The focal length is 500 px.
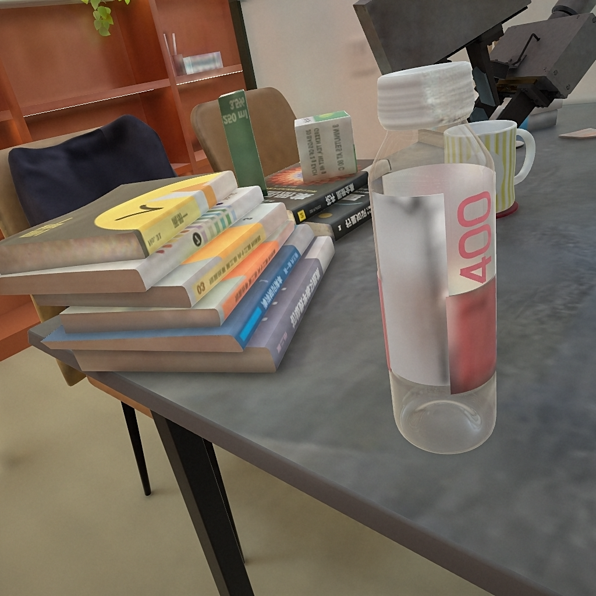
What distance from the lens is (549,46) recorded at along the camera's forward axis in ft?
2.000

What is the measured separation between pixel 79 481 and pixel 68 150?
898mm

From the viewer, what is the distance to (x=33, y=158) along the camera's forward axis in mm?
1025

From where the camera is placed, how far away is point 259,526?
1166 millimetres

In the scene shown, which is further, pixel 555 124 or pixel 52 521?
pixel 52 521

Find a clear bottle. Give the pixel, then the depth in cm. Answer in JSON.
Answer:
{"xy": [422, 295], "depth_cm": 23.2}

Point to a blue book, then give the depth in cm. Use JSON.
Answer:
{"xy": [280, 266], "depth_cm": 47.1}

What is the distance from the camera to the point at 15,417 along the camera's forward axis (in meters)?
1.758

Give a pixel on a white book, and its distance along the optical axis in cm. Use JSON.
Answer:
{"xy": [76, 283], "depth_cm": 39.6}

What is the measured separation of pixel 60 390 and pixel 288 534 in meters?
1.146

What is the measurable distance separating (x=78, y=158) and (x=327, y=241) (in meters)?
0.777

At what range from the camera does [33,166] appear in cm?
101.7

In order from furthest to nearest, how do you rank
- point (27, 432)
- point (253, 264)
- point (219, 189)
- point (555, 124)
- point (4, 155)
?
point (27, 432)
point (4, 155)
point (555, 124)
point (219, 189)
point (253, 264)

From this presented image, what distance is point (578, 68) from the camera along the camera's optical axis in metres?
0.595

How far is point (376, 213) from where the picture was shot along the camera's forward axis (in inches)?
9.13

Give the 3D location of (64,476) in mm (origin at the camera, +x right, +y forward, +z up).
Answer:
(-666, 1436, -510)

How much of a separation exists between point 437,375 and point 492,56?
0.627 meters

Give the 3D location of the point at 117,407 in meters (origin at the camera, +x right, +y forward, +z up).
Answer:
(-0.611, 1.704, -0.369)

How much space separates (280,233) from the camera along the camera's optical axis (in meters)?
0.513

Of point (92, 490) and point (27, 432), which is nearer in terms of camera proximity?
point (92, 490)
